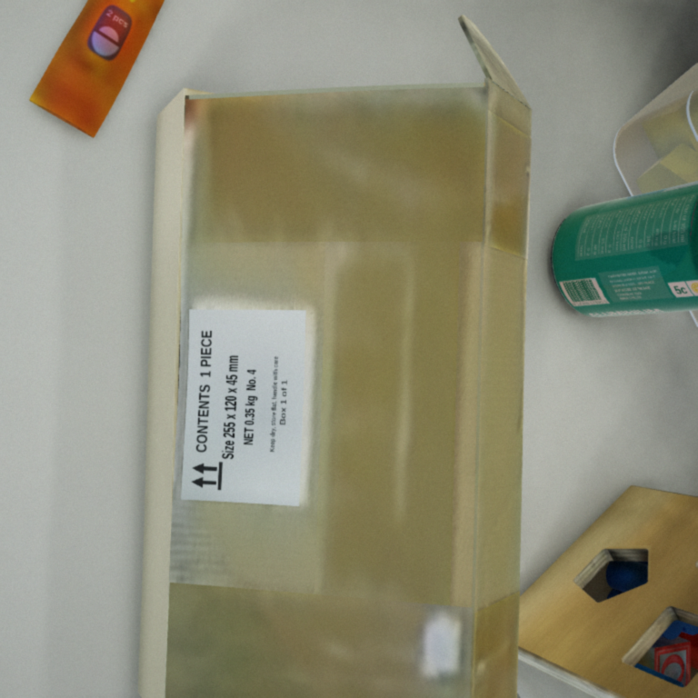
**What's the depth of the spot at (x=502, y=684) in this frame, in cm? Return JSON.**
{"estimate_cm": 32.0}

**What's the range from the camera to the orange packet near (x=97, y=44), in cm? Return JSON.**
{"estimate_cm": 35.0}

**Please tell me the depth of the cardboard box near (x=395, y=506) as seen from the camera. (in cm) Return JSON.**
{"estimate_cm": 30.5}

